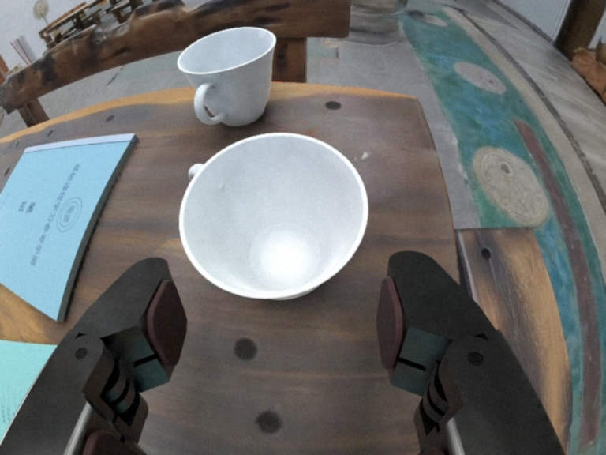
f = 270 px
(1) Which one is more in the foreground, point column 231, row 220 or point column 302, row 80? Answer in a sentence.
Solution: Weighing point column 231, row 220 against point column 302, row 80 for camera distance, the nearer is point column 231, row 220.
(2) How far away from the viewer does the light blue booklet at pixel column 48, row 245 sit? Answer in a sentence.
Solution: The light blue booklet at pixel column 48, row 245 sits 7.6 inches from the camera.
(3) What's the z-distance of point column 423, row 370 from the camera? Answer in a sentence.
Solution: The distance from the camera to point column 423, row 370 is 3.0 inches.
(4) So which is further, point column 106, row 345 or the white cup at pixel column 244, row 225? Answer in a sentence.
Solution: Comparing point column 106, row 345 with the white cup at pixel column 244, row 225, the object at greater depth is the white cup at pixel column 244, row 225.
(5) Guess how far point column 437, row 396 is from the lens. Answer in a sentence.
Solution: Point column 437, row 396 appears at a camera distance of 2.3 inches.
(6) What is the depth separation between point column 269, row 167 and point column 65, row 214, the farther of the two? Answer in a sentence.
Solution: The distance from the camera to point column 65, row 214 exceeds that to point column 269, row 167 by 2.0 inches.
